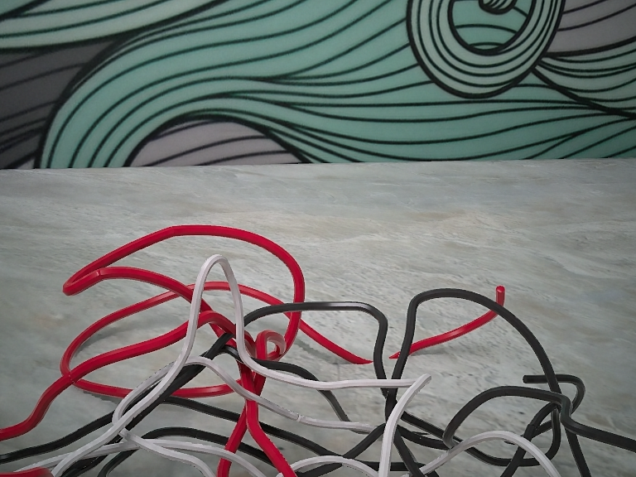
nearer item, pixel 426,142 vs pixel 228,268:
pixel 228,268
the red cable at 66,368 to the black cable at 578,428 straight line (inches):
7
the red cable at 66,368 distance from viewpoint (inches):
13
farther from camera (the white cable at 174,368 vs pixel 578,334):
pixel 578,334
pixel 321,367 camera distance (inches):
14
